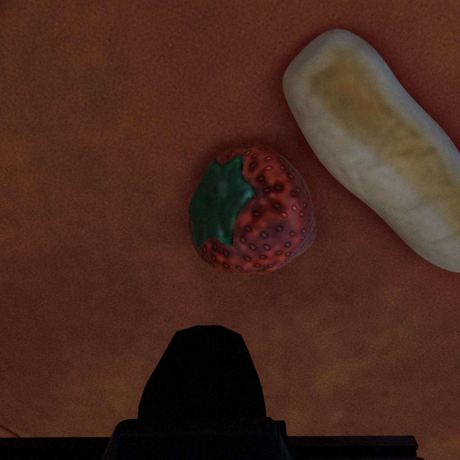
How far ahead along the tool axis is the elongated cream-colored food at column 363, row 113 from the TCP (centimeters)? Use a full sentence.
Along the gripper's pointing direction, the elongated cream-colored food at column 363, row 113 lies ahead of the fingertips by 2.1 centimeters.
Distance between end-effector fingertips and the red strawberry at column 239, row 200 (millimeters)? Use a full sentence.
The red strawberry at column 239, row 200 is located 48 millimeters from the end effector's fingertips.
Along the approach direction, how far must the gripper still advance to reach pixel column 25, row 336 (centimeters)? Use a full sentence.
Depth-wise, along the approach, pixel column 25, row 336 lies in front of the fingers by 4.0 centimeters.
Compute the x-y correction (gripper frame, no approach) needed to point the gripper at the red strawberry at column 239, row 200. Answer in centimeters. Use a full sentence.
Aligning the claw with the red strawberry at column 239, row 200 in the end effector's frame takes 0.9 centimeters to the right and 4.6 centimeters up.
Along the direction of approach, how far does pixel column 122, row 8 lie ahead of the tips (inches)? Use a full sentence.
Along the tool axis, pixel column 122, row 8 sits beyond the tool tip by 1.7 inches.
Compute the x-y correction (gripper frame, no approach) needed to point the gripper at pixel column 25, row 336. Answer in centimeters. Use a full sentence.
The in-plane displacement from the gripper axis to pixel column 25, row 336 amounts to 7.6 centimeters to the left and 2.4 centimeters down.
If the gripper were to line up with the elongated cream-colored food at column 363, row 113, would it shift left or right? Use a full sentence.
To bring the tool in line with the elongated cream-colored food at column 363, row 113, nudge it right.
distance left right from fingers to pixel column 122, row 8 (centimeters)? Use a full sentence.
The TCP must translate sideways to align with pixel column 122, row 8, by 2.7 centimeters to the left.
